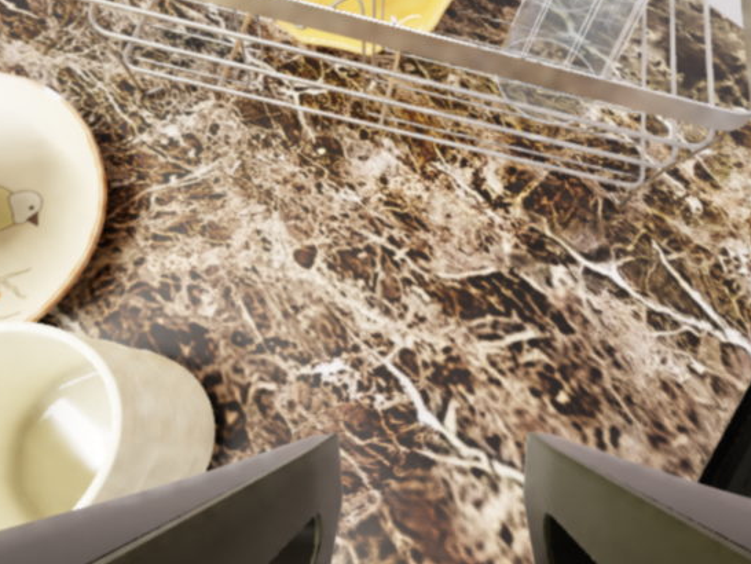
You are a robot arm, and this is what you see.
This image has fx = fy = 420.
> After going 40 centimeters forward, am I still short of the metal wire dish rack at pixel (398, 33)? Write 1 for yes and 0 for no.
0
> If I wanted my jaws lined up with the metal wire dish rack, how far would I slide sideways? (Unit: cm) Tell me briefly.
1.7 centimeters to the left or so.
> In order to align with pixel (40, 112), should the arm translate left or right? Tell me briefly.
left
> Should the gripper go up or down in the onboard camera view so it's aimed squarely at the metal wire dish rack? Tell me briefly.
Up, toward the metal wire dish rack.
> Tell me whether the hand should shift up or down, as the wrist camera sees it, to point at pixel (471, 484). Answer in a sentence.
Shift down, then it points at pixel (471, 484).
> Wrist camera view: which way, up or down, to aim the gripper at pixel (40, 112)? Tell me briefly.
Direction: up.
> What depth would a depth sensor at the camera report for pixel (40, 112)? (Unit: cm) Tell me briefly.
Somewhere near 26.3 centimeters.
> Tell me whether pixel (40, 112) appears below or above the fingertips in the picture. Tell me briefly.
Pixel (40, 112) appears above the fingertips in the picture.
